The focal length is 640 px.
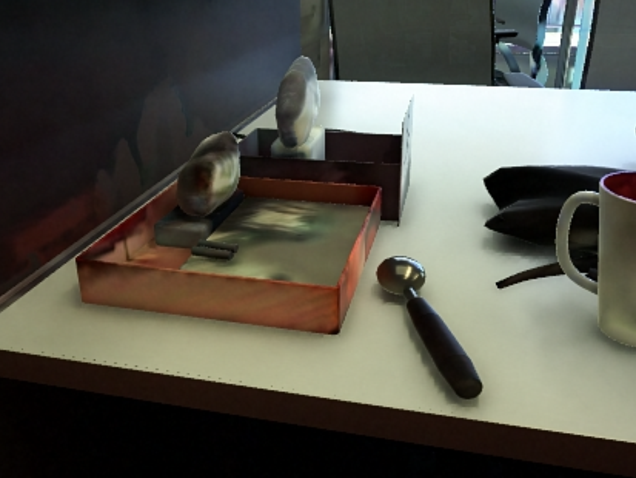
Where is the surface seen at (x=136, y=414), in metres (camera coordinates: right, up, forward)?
(-0.247, -0.236, 0.882)

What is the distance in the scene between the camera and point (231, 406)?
1.619 feet

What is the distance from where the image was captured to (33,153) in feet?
2.008

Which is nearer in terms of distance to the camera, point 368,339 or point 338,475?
point 368,339

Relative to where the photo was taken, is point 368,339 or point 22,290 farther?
point 22,290

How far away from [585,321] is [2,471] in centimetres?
55.5

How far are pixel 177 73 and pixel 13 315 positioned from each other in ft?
1.480

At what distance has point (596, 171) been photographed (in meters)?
0.756

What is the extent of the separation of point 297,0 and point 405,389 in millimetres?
1205

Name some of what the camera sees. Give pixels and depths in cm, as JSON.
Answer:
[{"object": "red tray", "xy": [134, 258], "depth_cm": 67.0}, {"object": "ice cream scoop", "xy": [442, 341], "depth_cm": 49.7}, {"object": "caddy", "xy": [365, 159], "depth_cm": 87.6}, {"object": "chair", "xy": [538, 65], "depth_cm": 239.4}]

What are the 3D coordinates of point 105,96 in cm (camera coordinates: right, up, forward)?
(-24.3, 16.3, 72.5)

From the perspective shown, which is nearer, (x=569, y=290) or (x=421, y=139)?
(x=569, y=290)

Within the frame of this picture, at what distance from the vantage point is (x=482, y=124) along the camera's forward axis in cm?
118.4

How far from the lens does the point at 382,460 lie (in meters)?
1.457

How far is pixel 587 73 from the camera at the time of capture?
1622 mm

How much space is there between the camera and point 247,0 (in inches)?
45.10

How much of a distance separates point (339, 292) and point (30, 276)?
0.314 metres

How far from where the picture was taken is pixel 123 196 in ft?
2.588
